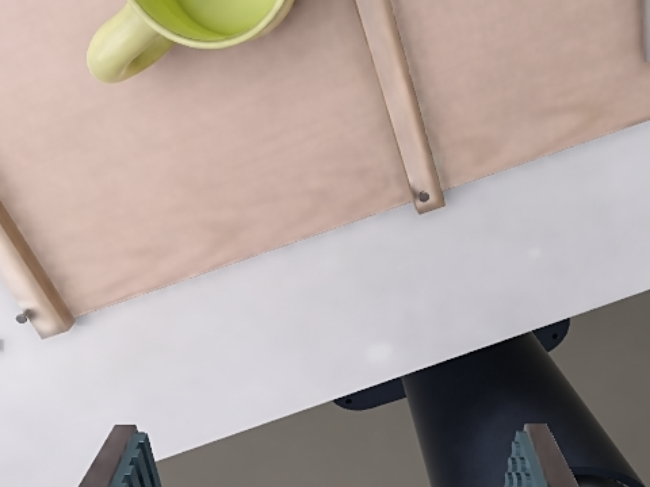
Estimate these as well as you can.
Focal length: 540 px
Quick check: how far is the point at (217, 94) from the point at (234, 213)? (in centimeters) 7.9
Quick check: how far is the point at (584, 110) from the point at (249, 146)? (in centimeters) 22.4
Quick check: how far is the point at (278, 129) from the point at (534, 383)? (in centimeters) 29.5
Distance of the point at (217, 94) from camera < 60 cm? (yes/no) yes
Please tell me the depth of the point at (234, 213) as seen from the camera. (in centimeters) 37.5
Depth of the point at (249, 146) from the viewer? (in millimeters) 358
